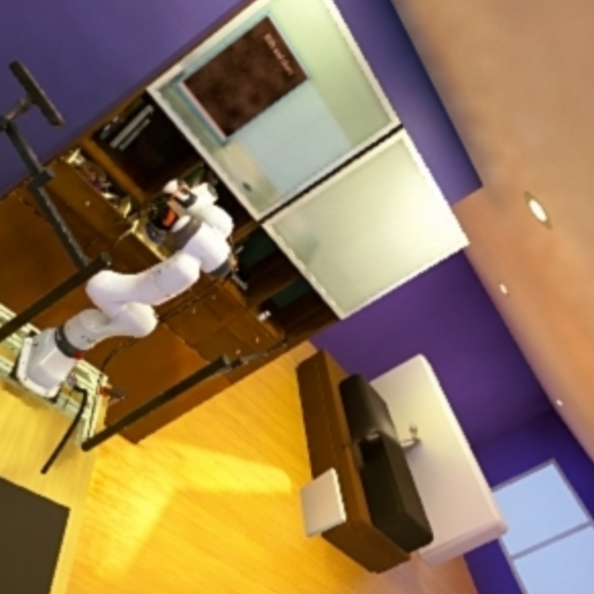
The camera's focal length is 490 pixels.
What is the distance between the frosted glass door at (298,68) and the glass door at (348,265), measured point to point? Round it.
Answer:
3 feet.
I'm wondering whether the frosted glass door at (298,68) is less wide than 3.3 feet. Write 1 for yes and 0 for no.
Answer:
1
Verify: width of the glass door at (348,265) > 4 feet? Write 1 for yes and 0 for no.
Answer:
0
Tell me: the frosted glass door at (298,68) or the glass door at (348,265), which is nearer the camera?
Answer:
The frosted glass door.
